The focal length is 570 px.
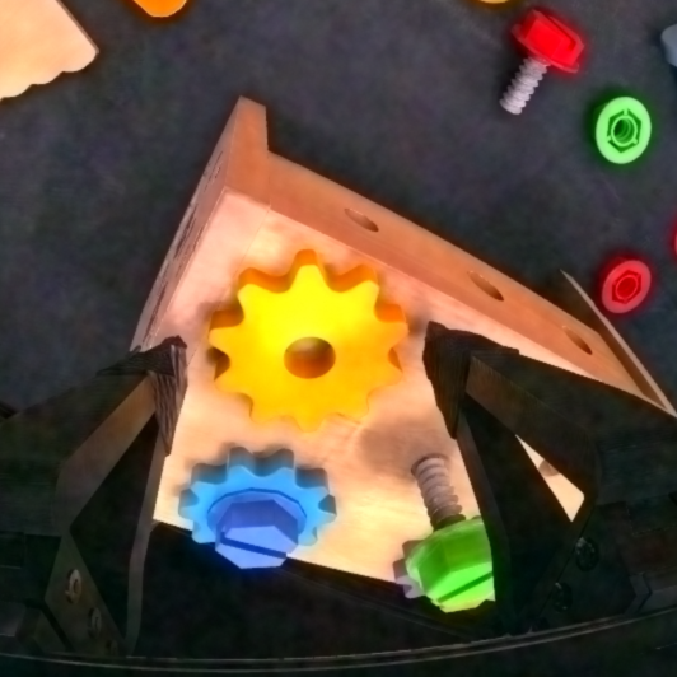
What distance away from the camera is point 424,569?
157 mm

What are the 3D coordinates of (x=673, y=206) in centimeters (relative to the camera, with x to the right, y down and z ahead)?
(19.7, -7.6, 28.6)

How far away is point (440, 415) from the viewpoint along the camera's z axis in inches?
6.97

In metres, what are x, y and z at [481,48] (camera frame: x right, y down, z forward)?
(0.069, -0.130, 0.231)

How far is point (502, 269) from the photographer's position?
0.299 meters

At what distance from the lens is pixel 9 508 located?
6.6 cm

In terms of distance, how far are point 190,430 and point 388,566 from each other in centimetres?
11.2

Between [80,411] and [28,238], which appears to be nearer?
[80,411]

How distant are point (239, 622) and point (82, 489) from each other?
335mm

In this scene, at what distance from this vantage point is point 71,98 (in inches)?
8.63

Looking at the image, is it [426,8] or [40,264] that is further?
[40,264]

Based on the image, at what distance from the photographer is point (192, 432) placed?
0.558 feet

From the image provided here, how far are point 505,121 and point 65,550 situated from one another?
256mm

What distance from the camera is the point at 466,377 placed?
0.124 m

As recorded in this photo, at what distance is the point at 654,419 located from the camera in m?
0.081

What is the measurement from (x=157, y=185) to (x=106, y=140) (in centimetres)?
3.2

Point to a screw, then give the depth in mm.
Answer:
(250,533), 169 mm
